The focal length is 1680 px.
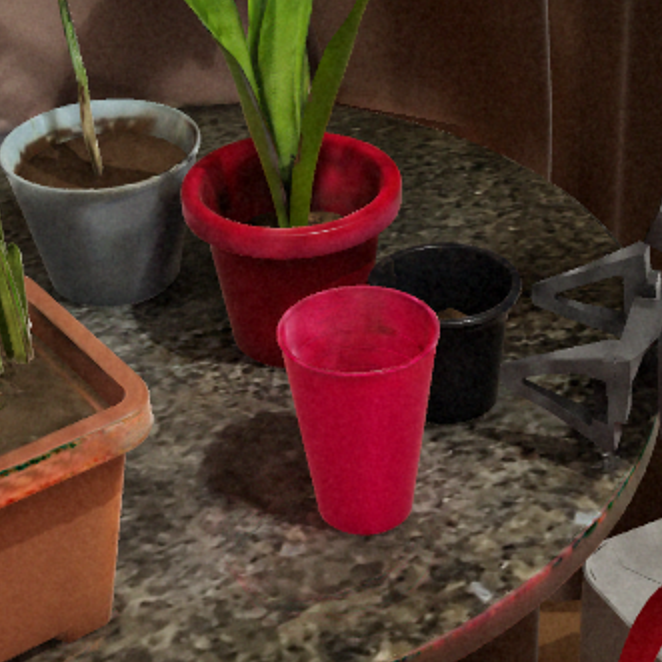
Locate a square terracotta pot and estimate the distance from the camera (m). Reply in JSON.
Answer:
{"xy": [37, 427], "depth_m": 0.853}

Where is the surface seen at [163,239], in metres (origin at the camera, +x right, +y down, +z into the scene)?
(-0.119, -0.065, 1.179)

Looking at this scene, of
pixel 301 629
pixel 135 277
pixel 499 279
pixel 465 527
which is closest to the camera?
pixel 301 629

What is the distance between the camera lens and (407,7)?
1371mm

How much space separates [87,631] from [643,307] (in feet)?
1.23

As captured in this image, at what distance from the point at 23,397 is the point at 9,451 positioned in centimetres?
4.3

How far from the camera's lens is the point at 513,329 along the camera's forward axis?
116.0cm

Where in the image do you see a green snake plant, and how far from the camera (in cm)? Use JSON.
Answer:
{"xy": [281, 91], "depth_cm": 109.1}

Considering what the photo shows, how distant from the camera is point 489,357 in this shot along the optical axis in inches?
41.18

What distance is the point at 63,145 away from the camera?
1232 mm

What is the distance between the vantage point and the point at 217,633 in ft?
3.03

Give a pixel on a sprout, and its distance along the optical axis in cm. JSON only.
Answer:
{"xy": [77, 61], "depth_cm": 115.8}

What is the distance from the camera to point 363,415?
36.22 inches

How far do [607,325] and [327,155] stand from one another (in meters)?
0.22

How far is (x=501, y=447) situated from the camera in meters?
1.05

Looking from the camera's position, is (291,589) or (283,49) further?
(283,49)

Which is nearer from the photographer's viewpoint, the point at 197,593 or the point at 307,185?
the point at 197,593

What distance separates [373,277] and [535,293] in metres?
0.11

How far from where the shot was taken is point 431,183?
4.392ft

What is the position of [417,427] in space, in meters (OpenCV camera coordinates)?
(0.048, 0.054, 0.949)
